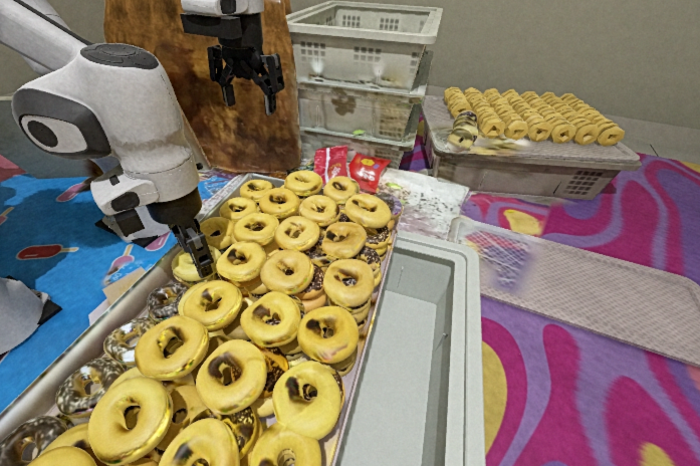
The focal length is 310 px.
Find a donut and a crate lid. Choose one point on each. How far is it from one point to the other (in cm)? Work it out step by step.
Donut: at (111, 453), depth ≈ 30.3 cm
Crate lid: at (566, 295), depth ≈ 78.5 cm
Offset in the image plane ≈ 79.8 cm
Depth offset = 78.5 − 30.3 = 48.2 cm
Distance = √(offset in the image plane² + depth offset²) = √(79.8² + 48.2²) = 93.2 cm
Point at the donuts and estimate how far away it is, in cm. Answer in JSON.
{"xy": [533, 125], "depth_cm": 103.6}
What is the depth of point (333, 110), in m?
1.062
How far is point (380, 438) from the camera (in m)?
0.545
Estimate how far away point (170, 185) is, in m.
0.414
